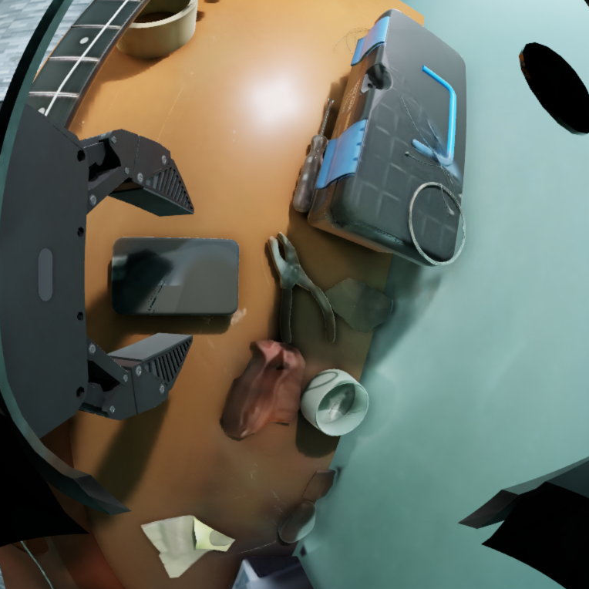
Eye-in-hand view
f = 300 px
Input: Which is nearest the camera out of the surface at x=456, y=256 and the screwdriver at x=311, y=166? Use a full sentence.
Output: When the surface at x=456, y=256 and the screwdriver at x=311, y=166 are compared by distance to the camera, the closer is the surface at x=456, y=256.
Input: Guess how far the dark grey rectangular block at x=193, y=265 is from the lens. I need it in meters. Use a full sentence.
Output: Judging by eye, the dark grey rectangular block at x=193, y=265 is 0.224 m from the camera.
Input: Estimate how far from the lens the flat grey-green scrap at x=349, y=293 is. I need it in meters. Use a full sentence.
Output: The range from the camera to the flat grey-green scrap at x=349, y=293 is 0.287 m.
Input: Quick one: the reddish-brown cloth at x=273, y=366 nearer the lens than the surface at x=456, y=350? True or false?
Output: false
